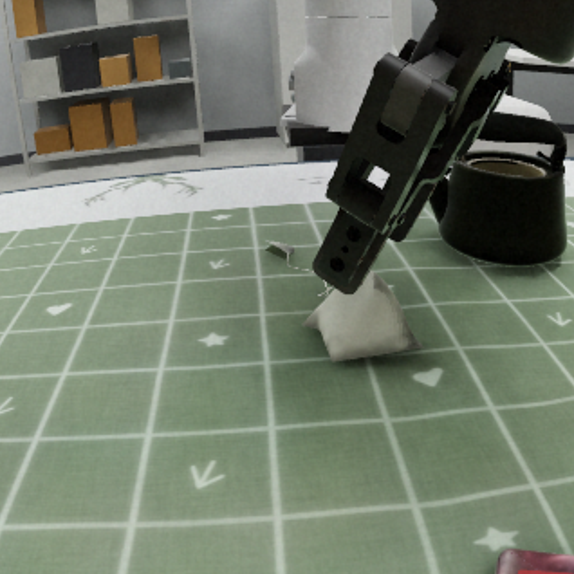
I want to know how far the teabag at (360, 311) is from the camera. Measure in m. Roughly is fine. Digits only.
0.28
Which has the lower depth value, point (8, 329) or point (132, 417)?
point (132, 417)
Say how far point (560, 11) is from the teabag at (360, 311). Measure in m. Roughly is fine. Digits only.
0.16
quick q: point (466, 571) under 0.34 m from the cam? (Y/N)
Y.
How far into the scene is point (414, 109), counting from the camera? Measure in m. Roughly is fine. Digits only.
0.17
Depth check: which is nearer the camera, point (443, 444) or point (560, 11)?
point (560, 11)
Roughly how far is point (132, 417) from point (466, 571) in the actual scene? Measure in m. Roughly is fine. Digits only.
0.15
